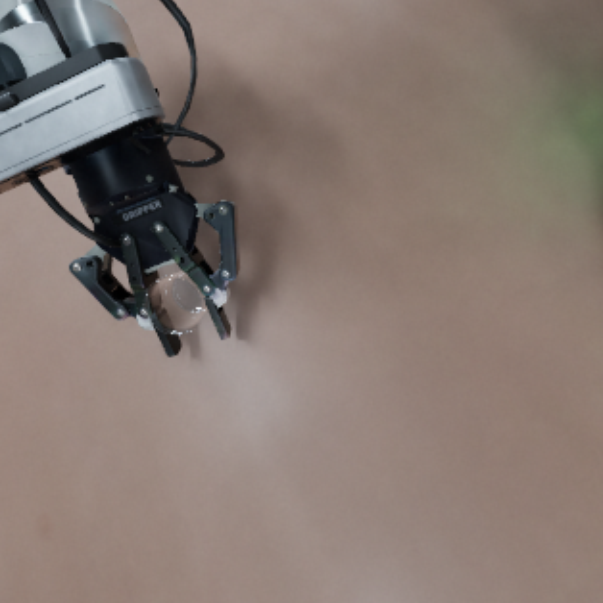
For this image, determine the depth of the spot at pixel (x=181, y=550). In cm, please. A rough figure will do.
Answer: 26 centimetres.
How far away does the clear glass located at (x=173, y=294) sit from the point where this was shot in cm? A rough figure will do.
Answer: 26 centimetres.
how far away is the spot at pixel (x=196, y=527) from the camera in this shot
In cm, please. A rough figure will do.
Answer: 26 centimetres.
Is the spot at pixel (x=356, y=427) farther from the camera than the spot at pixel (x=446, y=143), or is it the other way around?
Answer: The spot at pixel (x=446, y=143).
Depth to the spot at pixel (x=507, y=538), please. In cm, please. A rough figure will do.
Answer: 26 centimetres.
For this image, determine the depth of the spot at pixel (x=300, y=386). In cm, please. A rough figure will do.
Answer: 28 centimetres.
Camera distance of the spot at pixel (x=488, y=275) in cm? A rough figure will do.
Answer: 29 centimetres.
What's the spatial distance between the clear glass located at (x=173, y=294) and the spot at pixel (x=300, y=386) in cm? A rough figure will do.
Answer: 14 centimetres.
